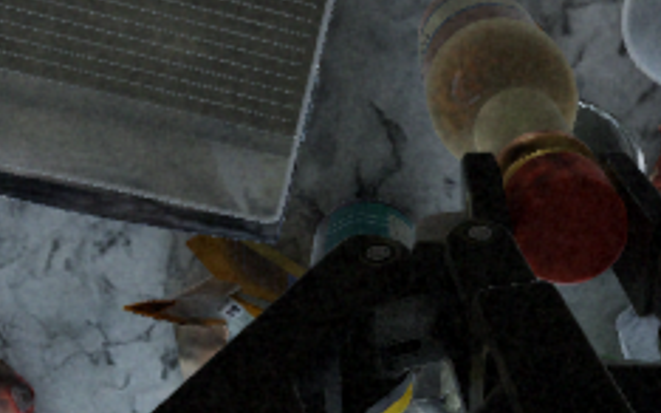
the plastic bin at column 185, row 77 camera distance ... 0.487 metres.
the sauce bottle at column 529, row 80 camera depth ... 0.186 metres.
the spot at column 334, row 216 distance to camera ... 0.510 metres.
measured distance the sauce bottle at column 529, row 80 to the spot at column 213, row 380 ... 0.129 metres.
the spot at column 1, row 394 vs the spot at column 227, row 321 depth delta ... 0.133 metres.
